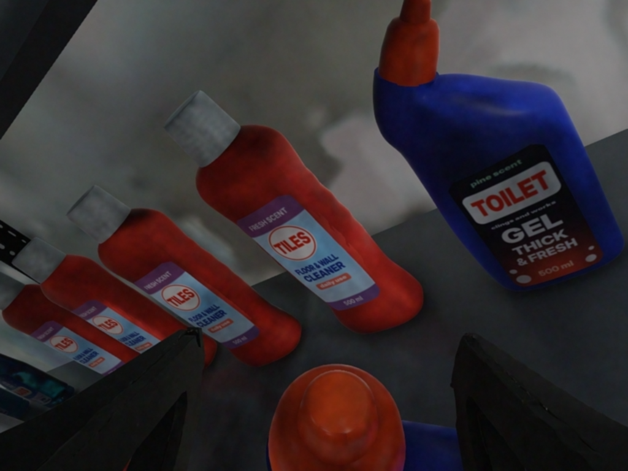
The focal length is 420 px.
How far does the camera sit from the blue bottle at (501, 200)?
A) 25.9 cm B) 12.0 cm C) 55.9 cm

A

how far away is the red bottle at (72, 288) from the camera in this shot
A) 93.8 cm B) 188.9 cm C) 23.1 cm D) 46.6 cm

D

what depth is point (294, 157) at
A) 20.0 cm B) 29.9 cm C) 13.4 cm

B

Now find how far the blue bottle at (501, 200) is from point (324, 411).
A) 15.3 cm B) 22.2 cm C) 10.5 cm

B

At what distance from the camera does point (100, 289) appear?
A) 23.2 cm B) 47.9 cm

B

